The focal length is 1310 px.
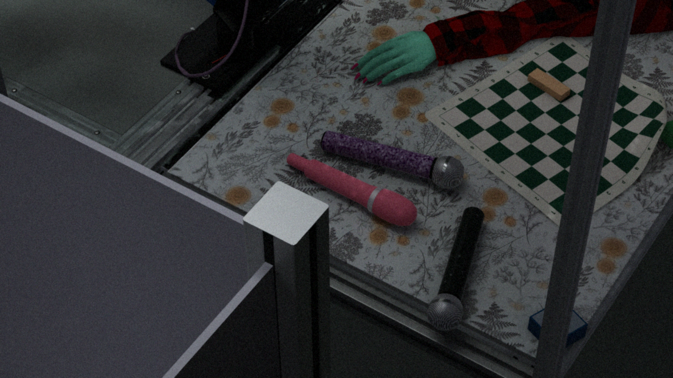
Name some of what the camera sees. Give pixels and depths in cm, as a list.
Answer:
- small tan wooden block (561, 89): 225.5 cm
- black microphone (441, 315): 190.4 cm
- purple glitter microphone (434, 169): 209.5 cm
- pink rod (350, 188): 208.0 cm

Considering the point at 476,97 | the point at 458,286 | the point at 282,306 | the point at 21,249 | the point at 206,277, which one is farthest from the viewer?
the point at 476,97

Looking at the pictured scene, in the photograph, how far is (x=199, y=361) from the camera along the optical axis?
796 mm

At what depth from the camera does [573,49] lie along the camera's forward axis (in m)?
2.348

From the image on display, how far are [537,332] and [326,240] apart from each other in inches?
44.04

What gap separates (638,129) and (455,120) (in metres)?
0.306

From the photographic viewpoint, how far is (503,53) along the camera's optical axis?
7.671 feet

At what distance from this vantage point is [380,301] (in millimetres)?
2014

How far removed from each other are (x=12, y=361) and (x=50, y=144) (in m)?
0.393

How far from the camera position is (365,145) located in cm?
213.7

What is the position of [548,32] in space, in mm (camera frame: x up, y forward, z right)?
(283, 2358, 383)

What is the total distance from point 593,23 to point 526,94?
207 mm

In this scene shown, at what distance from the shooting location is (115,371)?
3.706 ft

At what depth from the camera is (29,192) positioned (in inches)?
39.47

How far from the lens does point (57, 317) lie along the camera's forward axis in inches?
44.36

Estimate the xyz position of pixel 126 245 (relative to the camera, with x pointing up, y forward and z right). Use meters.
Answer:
(-0.042, 0.968, -0.156)

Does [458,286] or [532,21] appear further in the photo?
[532,21]
